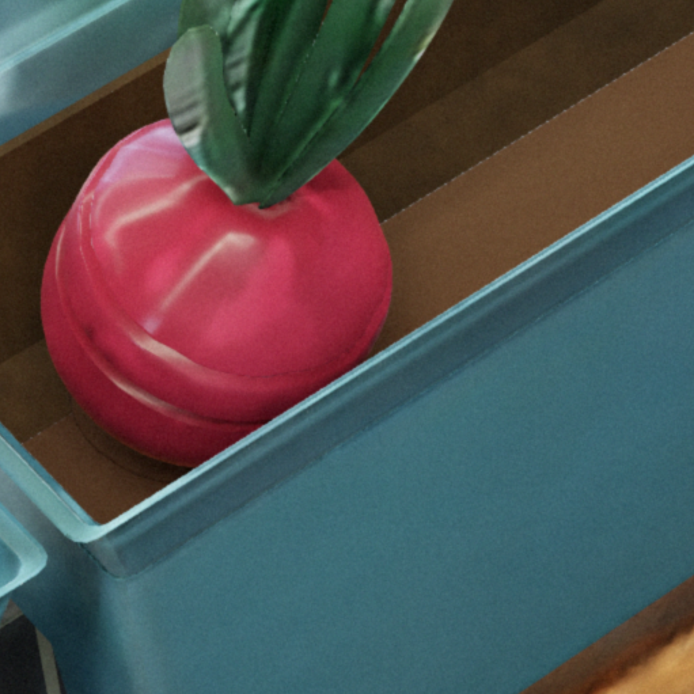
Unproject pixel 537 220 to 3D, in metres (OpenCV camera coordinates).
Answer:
(0.030, -0.020, 0.632)

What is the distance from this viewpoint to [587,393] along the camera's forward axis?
0.607 meters

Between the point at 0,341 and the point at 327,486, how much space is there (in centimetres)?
8.2

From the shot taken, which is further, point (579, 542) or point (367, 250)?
point (579, 542)

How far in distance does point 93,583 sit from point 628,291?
0.302ft

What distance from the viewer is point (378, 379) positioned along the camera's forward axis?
1.841ft

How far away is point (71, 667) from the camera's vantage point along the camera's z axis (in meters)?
0.609

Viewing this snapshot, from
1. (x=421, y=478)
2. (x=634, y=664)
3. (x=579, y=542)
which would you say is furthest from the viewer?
(x=634, y=664)

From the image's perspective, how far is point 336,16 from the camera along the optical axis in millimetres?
544

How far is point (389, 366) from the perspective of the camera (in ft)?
1.837

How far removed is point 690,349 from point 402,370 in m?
0.071

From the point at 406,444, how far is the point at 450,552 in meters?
0.035

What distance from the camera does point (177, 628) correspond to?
0.574 m

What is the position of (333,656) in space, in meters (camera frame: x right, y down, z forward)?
(-0.002, 0.047, 0.610)

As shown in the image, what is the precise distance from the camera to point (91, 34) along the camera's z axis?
61.7 cm

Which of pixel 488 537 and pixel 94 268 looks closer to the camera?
pixel 94 268

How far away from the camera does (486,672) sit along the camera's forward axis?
64.7cm
